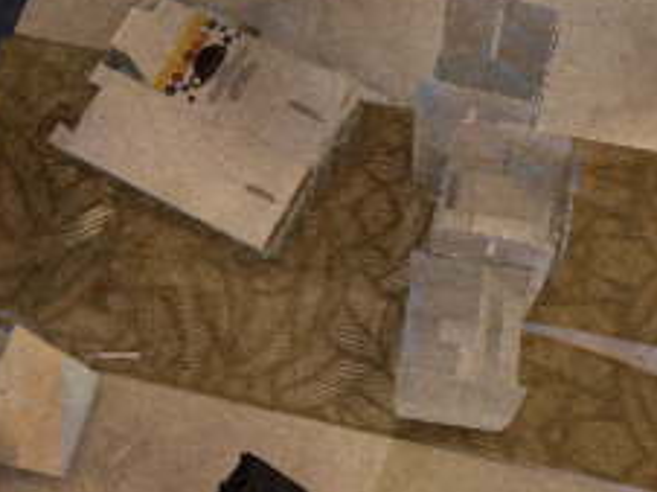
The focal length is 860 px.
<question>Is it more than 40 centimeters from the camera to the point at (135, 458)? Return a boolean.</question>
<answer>True</answer>
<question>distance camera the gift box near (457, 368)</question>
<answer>82.7 centimeters.</answer>
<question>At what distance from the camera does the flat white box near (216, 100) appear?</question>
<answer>90.4 centimeters.</answer>
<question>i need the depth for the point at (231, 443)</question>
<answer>82.8 centimeters.</answer>
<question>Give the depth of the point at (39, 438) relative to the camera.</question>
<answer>75.4 centimeters.</answer>
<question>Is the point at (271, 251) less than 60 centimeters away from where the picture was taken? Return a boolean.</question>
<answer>False</answer>
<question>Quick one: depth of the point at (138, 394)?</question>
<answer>85.1 centimeters.</answer>
